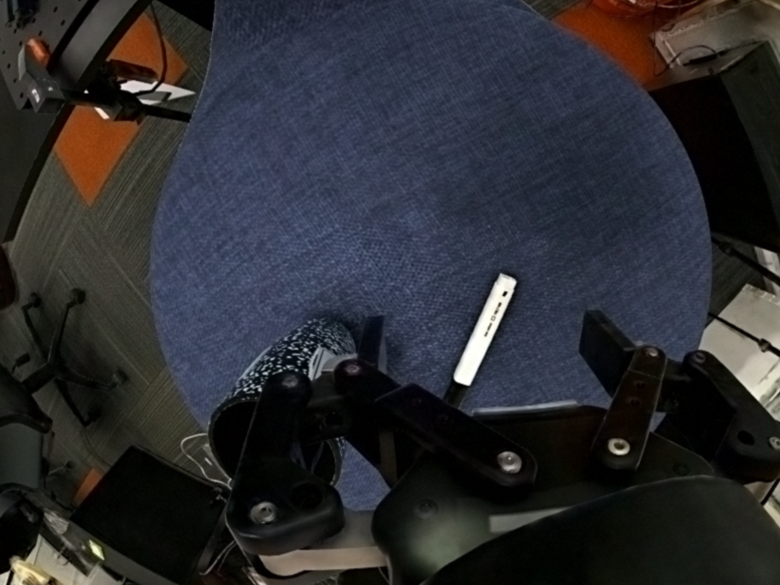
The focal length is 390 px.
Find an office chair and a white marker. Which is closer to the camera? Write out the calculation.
Office chair: pixel (22, 435), depth ≈ 66.1 cm
White marker: pixel (484, 339), depth ≈ 34.3 cm
Depths: 34.3 < 66.1
Closer to the camera: white marker
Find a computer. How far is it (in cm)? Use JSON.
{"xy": [132, 526], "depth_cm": 94.9}
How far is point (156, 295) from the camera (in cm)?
33.4
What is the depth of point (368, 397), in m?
0.10
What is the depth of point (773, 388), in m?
0.88
